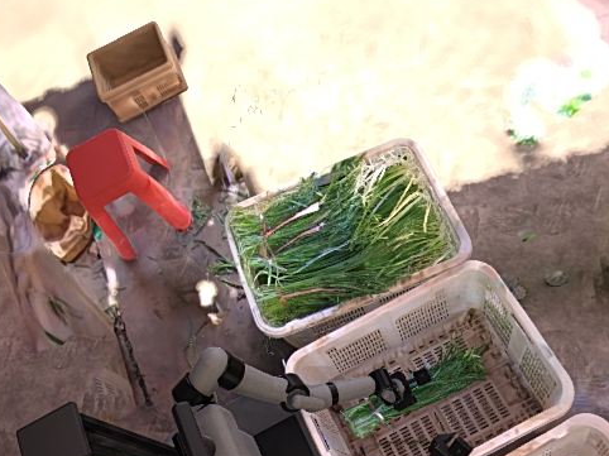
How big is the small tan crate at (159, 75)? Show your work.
Real size ≈ 33.3 cm
Edge pixels: (118, 37), (153, 107)
Apparent size = √((153 − 118)² + (107 − 37)²) = 78 px
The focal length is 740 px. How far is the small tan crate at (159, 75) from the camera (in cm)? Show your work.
Depth = focal length × real size ÷ apparent size = 740 × 33.3 ÷ 78 = 315.9 cm
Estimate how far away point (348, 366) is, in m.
2.44
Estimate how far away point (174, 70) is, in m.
3.13
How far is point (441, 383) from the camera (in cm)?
228.5
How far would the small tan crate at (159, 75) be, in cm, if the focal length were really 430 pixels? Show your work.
Depth = focal length × real size ÷ apparent size = 430 × 33.3 ÷ 78 = 183.6 cm
